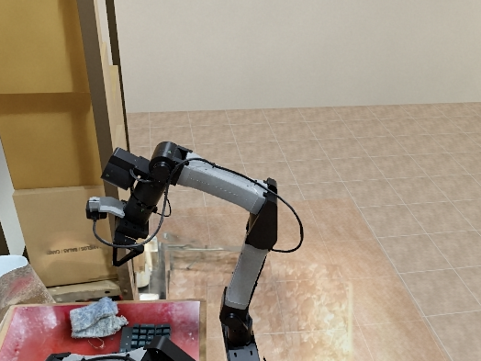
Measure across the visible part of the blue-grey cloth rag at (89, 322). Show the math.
Real size ≈ 12.4 cm
Edges: (71, 329), (118, 312)
Size in the image = √((118 - 71)² + (329 - 312)²) = 50 px
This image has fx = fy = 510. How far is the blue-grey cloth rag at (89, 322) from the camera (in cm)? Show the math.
Distance = focal length · real size / size in the image = 510 · 12.4 / 50 = 126.5 cm
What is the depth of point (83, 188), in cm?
140.4
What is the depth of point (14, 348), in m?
1.302
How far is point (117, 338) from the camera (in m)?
1.345
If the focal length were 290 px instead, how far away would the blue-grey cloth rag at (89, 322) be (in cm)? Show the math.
Distance = focal length · real size / size in the image = 290 · 12.4 / 50 = 71.9 cm
